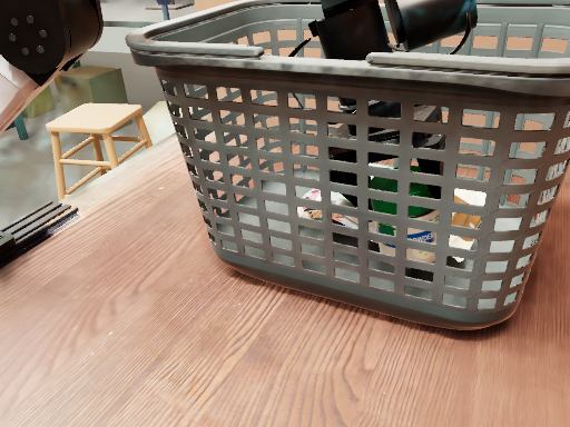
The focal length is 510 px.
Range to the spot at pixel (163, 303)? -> About 58.0 centimetres.
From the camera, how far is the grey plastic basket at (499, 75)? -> About 33.3 centimetres.
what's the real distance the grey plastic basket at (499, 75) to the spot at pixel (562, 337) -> About 29.8 centimetres.
